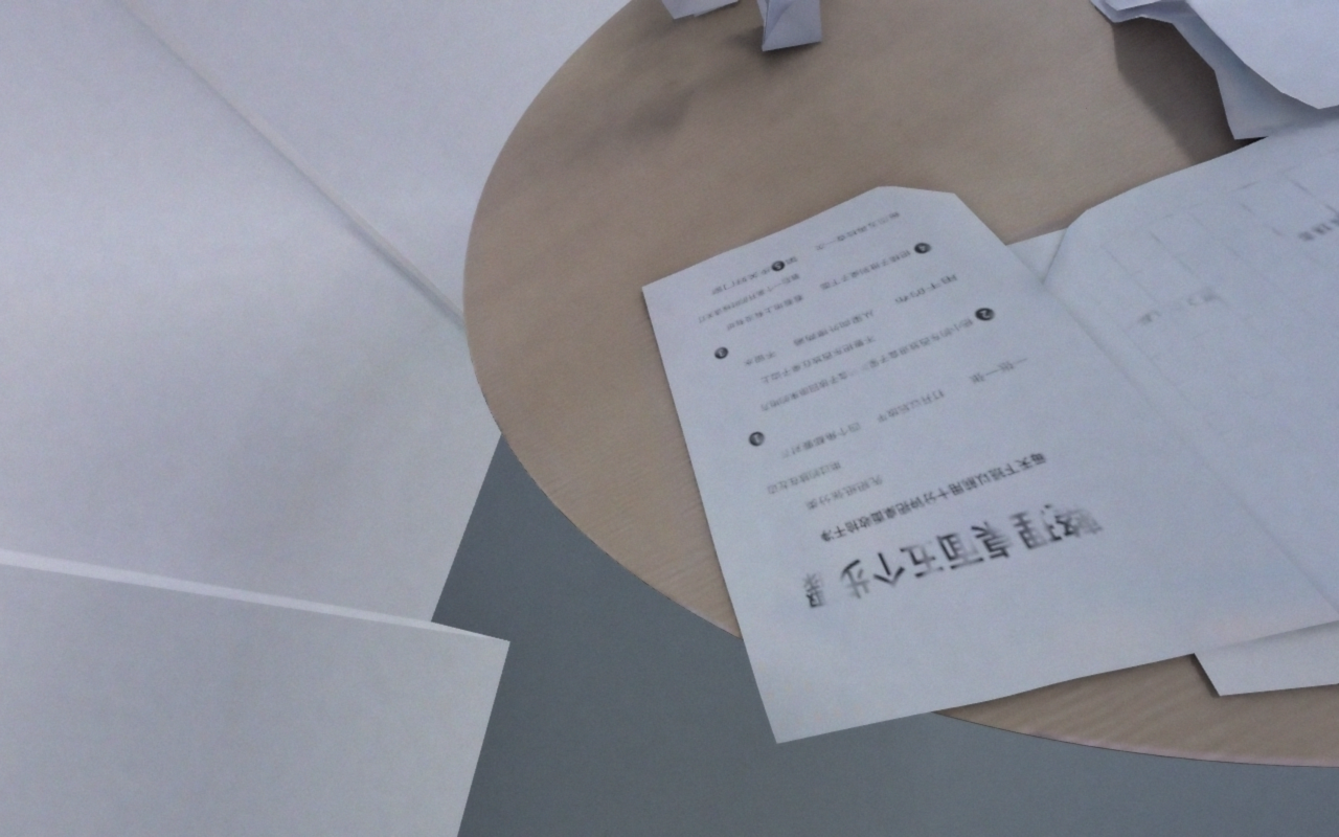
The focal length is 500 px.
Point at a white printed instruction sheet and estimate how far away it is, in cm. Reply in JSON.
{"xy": [996, 454], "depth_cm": 23.5}
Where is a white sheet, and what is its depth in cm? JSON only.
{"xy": [1271, 658], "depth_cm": 17.6}
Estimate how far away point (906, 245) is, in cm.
30.6
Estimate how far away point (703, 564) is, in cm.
25.6
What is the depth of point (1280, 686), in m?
0.17
